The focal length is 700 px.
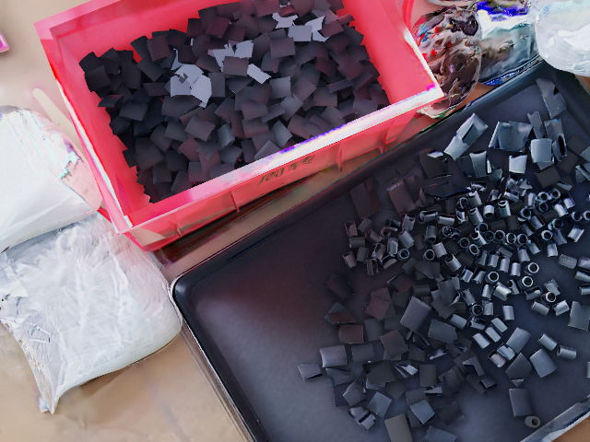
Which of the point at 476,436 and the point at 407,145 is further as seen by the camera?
the point at 407,145

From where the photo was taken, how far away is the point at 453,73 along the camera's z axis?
0.893m

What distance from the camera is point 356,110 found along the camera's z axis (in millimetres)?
855

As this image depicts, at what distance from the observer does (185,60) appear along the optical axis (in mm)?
862

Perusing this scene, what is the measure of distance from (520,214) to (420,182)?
0.130 metres

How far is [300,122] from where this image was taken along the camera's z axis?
85.5 cm

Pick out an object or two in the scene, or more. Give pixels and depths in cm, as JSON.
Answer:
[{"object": "flat grey tile", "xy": [373, 332], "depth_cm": 85.7}]

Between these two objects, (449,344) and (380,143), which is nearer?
(449,344)

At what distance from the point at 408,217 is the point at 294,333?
203 mm

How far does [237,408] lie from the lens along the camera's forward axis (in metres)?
0.818

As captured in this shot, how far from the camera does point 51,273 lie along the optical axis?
0.839 metres

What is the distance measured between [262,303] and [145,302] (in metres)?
0.144

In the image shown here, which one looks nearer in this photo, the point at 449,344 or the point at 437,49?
the point at 449,344

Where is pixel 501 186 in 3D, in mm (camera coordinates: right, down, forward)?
(266, -45, 900)

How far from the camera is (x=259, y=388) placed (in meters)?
0.849

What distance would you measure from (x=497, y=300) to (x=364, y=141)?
0.258 m

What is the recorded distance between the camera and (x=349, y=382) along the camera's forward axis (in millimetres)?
848

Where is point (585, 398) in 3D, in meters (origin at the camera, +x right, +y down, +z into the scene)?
(0.349, 0.213, 0.835)
